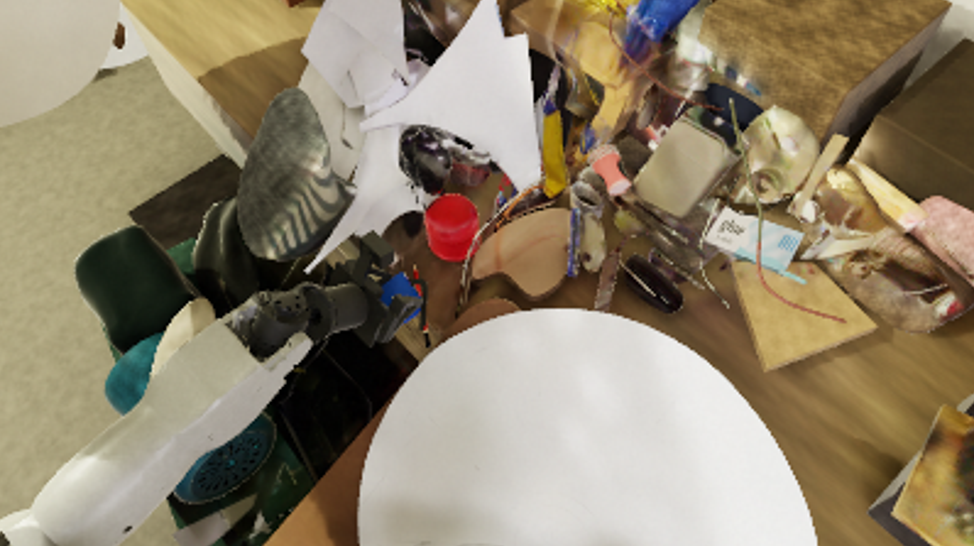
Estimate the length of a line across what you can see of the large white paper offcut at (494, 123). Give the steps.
Actual size ~ 25.0 cm
Endpoints: (433, 65), (540, 167)
Apparent size = sqrt((540 - 433)**2 + (167 - 65)**2) = 148 px
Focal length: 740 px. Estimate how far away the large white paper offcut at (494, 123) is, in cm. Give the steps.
Depth = focal length * actual size / apparent size = 740 * 25.0 / 148 = 125.0 cm
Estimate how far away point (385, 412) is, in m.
1.135
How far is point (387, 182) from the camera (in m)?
1.277
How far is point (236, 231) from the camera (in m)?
1.484
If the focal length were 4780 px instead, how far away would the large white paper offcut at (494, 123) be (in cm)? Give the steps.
Depth = focal length * actual size / apparent size = 4780 * 25.0 / 148 = 807.4 cm
